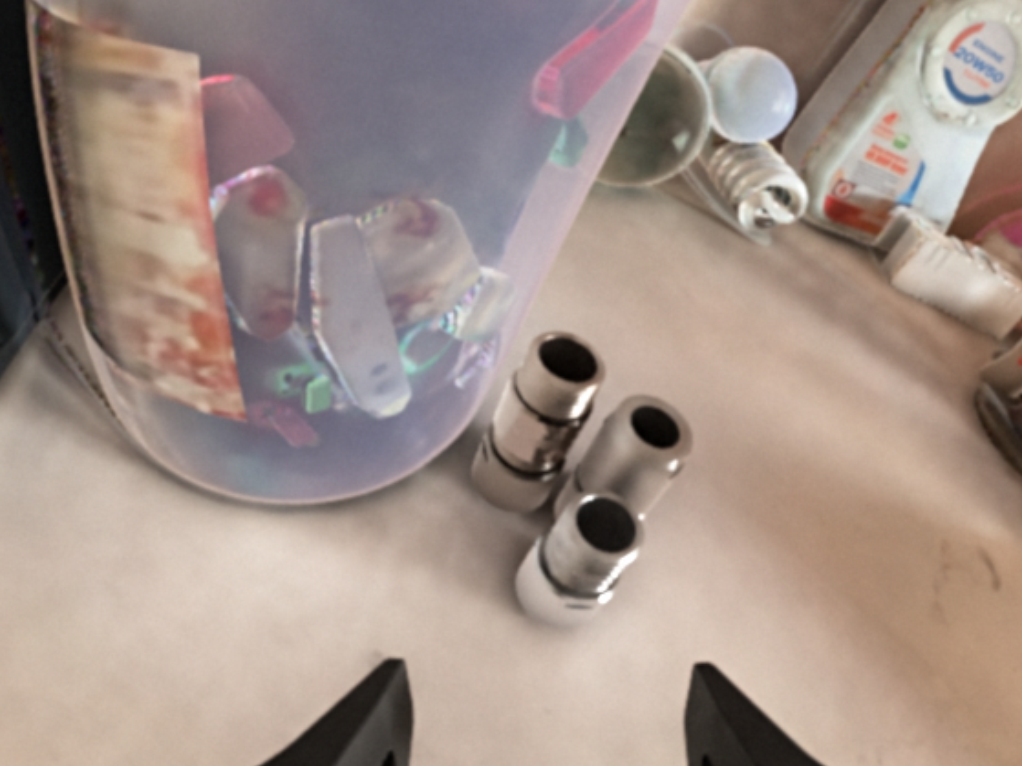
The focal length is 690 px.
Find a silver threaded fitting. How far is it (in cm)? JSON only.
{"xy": [560, 406], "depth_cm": 18.0}
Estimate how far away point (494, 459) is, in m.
0.201
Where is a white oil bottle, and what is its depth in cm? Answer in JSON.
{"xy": [913, 105], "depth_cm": 36.5}
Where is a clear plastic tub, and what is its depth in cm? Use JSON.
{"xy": [403, 37], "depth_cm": 8.6}
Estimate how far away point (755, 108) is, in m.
0.345
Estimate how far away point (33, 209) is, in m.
0.169
